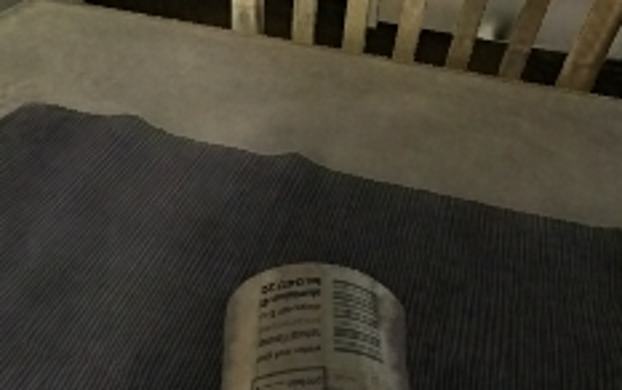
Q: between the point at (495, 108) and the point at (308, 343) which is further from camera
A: The point at (495, 108).
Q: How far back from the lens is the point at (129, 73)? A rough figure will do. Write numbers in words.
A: Forty-six centimetres.
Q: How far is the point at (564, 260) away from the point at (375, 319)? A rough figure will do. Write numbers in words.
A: Nineteen centimetres.
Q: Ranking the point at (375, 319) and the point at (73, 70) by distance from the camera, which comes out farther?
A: The point at (73, 70).
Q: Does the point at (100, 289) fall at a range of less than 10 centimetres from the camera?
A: No.
